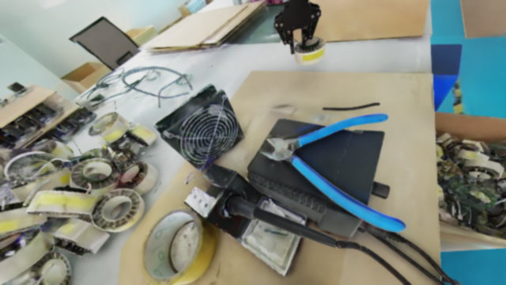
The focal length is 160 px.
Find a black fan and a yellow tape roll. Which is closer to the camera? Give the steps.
Black fan: at (203, 143), depth ≈ 29.9 cm
Yellow tape roll: at (156, 249), depth ≈ 23.2 cm
Depths: 23.2 < 29.9
Closer to the camera: yellow tape roll
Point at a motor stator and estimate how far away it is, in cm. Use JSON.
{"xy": [16, 162], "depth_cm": 29.7}
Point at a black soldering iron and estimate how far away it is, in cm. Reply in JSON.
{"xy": [234, 203], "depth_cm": 20.3}
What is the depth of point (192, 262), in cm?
19.4
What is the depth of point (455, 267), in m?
0.661
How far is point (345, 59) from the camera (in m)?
0.428
